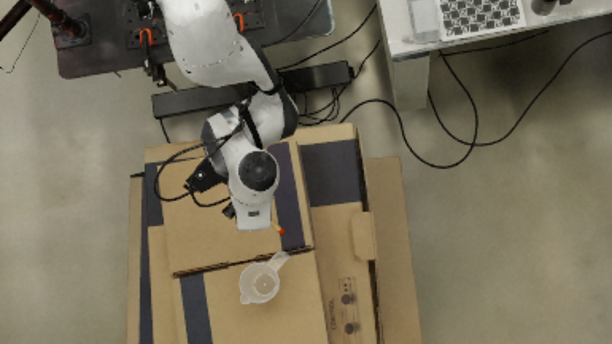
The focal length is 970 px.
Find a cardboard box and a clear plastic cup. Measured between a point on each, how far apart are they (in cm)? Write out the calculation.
Cardboard box: at (209, 333), depth ≈ 209.3 cm
Clear plastic cup: at (263, 277), depth ≈ 212.3 cm
Difference in the image plane ≈ 15.9 cm
Depth difference = 212.3 - 209.3 = 3.0 cm
Straight-line distance = √(difference in the image plane² + depth difference²) = √(15.9² + 3.0²) = 16.2 cm
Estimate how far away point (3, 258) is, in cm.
283.6
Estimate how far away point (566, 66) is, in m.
2.974
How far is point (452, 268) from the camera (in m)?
2.823
